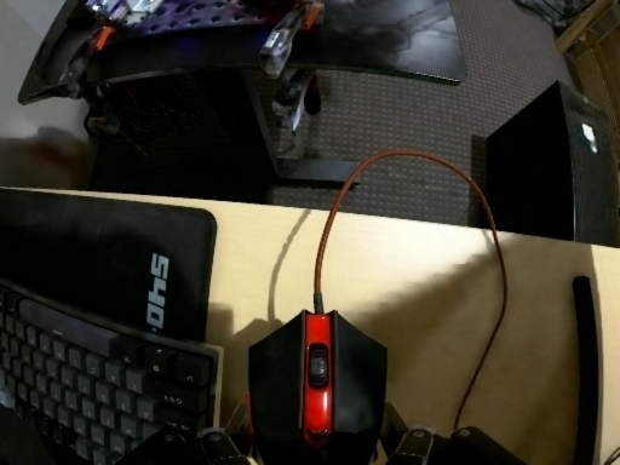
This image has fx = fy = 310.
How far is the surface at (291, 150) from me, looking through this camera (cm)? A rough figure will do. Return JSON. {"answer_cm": 101}
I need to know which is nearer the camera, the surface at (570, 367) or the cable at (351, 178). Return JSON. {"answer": "cable at (351, 178)"}
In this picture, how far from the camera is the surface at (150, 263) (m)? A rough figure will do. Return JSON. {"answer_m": 0.21}
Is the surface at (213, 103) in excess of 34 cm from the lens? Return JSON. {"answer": true}
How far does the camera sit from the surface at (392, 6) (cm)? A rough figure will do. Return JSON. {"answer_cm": 28}
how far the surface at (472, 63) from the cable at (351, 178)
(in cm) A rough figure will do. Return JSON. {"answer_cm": 134}
